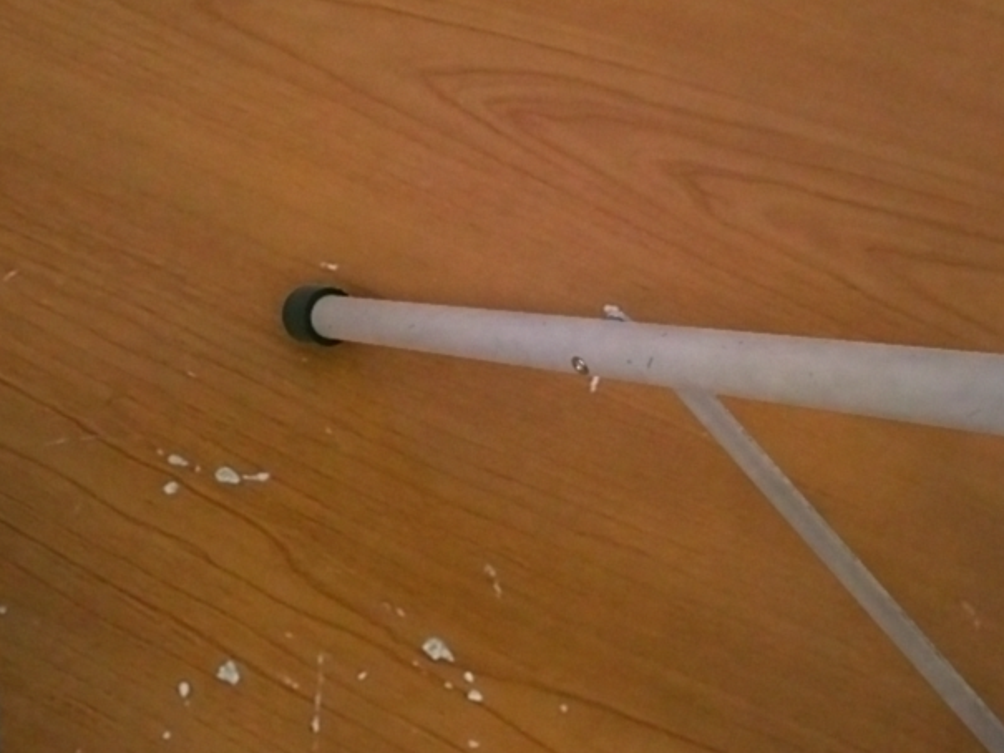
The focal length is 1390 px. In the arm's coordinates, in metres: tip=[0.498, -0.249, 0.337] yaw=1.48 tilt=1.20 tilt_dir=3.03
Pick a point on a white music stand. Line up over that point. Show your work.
White music stand: pixel (940, 385)
Where the gripper would land: below the picture
Error right in the picture ≈ 0.064 m
Error up in the picture ≈ 0.078 m
Picture right, in the arm's axes = (cos(yaw), sin(yaw)) = (cos(1.48), sin(1.48)) = (0.091, 0.996)
Picture up, in the arm's axes = (-sin(yaw), cos(yaw)) = (-0.996, 0.091)
Move = error right · picture right + error up · picture up = 0.064 · (0.091, 0.996) + 0.078 · (-0.996, 0.091) = (-0.072, 0.071) m
New position = tip + move = (0.498, -0.249) + (-0.072, 0.071) = (0.426, -0.178) m
Distance to move = √((-0.072)² + 0.071²) = 0.101 m
Lined up already (within 0.02 m)? 0.101 ≥ 0.02, so no
